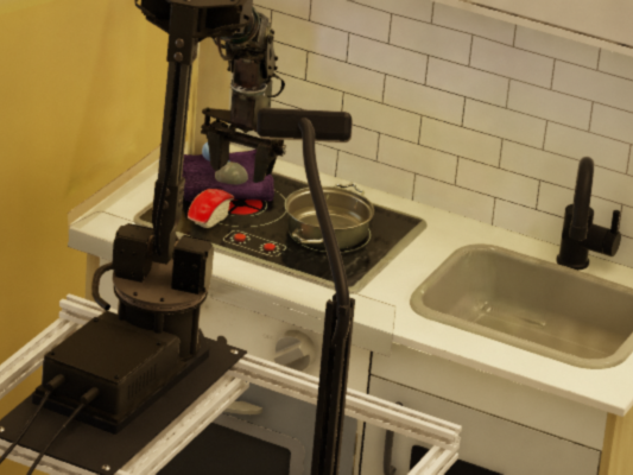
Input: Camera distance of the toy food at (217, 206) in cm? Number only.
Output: 320
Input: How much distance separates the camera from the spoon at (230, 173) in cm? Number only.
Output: 327
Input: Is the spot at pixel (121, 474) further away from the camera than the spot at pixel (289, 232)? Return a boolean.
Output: false
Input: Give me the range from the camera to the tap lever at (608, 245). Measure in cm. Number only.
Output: 317
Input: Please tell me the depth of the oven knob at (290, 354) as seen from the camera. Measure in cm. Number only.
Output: 311
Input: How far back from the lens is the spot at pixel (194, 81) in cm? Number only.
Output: 330
